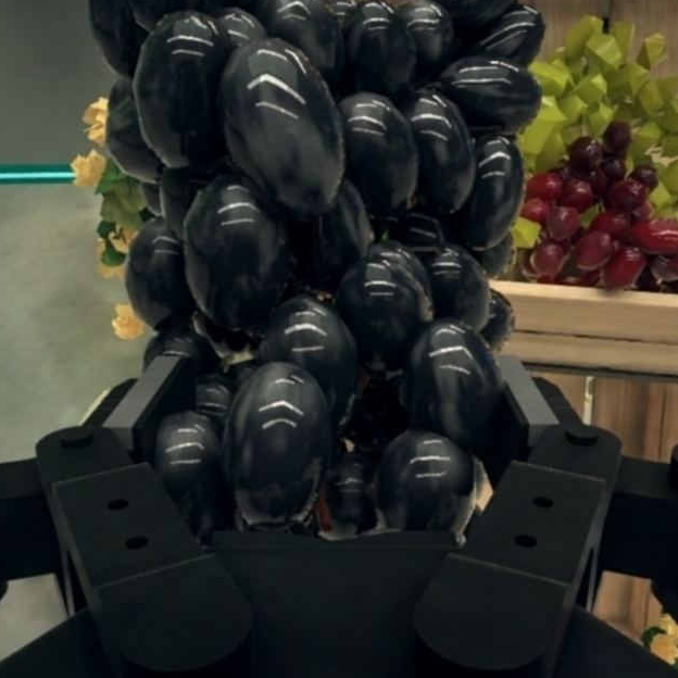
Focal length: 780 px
<question>Need the farther of the spot at pixel (233, 179) and the spot at pixel (104, 362) from the camera.</question>
<answer>The spot at pixel (104, 362).</answer>
<question>Which of the spot at pixel (514, 415) and the spot at pixel (32, 324) is at the greater distance from the camera?</question>
<answer>The spot at pixel (32, 324).</answer>
<question>What's the z-distance of the spot at pixel (407, 85) from the camera?</question>
<answer>About 17.7 cm.</answer>
<question>For this image, determine the depth of the spot at pixel (493, 449).</question>
<answer>About 14.7 cm.</answer>
<question>Tell me the distance between the spot at pixel (233, 179) and the spot at pixel (493, 449).</question>
<answer>About 6.9 cm.</answer>
<question>What's the depth to the spot at pixel (640, 84)?</question>
<answer>About 46.4 cm.</answer>
